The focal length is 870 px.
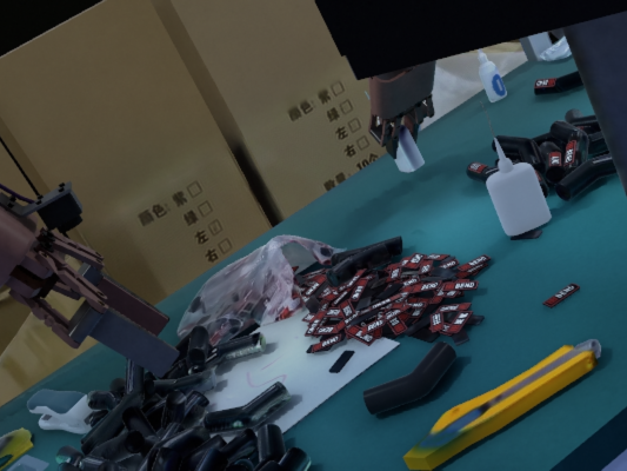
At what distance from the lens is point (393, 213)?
115.9 centimetres

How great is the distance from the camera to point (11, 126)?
2.706 metres

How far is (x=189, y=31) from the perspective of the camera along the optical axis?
2.961 metres

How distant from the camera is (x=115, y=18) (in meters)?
2.797

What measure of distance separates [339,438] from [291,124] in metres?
2.445

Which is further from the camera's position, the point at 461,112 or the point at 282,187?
the point at 282,187

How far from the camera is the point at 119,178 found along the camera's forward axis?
2868mm

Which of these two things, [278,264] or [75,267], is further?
[75,267]

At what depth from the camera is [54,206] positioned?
0.545 metres

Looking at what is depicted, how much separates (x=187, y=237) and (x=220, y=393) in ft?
6.850

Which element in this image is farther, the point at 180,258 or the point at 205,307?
the point at 180,258

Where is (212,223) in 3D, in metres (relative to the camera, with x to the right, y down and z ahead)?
(-0.352, -0.043, 3.021)

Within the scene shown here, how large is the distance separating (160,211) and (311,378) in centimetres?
214.1

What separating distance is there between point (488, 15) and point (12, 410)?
1.075m

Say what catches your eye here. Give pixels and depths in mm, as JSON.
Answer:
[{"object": "red black label", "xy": [378, 330], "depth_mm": 884}, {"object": "yellow utility knife", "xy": [473, 417], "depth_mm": 681}]

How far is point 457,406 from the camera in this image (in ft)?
2.306

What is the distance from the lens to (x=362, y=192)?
1287mm

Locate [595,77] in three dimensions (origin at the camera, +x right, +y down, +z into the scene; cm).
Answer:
(11.2, -6.3, 34.9)
